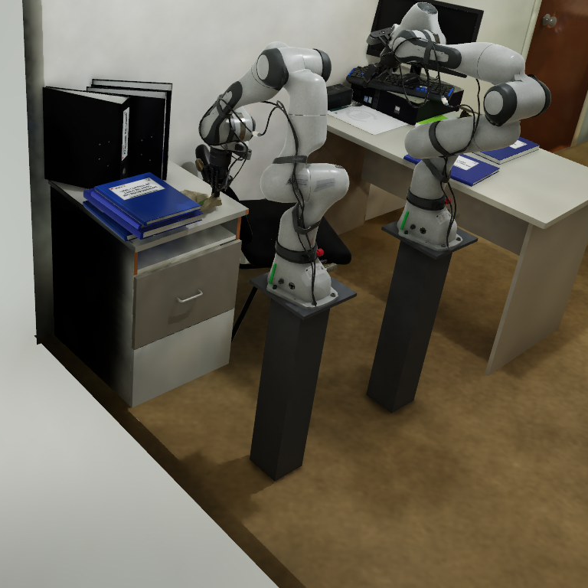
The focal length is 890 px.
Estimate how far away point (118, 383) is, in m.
3.339
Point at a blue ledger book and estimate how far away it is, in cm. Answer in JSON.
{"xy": [148, 189], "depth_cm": 302.1}
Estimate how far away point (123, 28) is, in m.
3.165
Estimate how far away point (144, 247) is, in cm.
293.5
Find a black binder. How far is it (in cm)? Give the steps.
Position in the image: (75, 150)
Endpoints: (83, 187), (86, 91)
Span in pixels = √((86 − 83)² + (187 − 91)²) = 96 px
Actual span ≈ 34.6 cm
Distance from the camera = focal length × actual span / span in pixels = 890 × 34.6 / 96 = 320.8 cm
